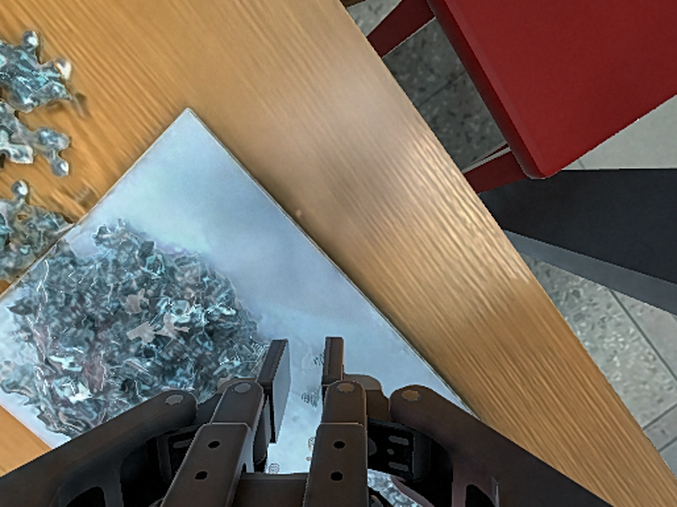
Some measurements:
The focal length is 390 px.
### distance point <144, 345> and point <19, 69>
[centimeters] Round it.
14 centimeters

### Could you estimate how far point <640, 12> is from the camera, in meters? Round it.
0.44 meters

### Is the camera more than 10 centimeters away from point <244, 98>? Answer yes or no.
yes

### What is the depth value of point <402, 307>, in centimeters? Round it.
21 centimeters

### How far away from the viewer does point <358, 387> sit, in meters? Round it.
0.12 meters

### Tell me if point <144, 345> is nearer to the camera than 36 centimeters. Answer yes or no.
yes

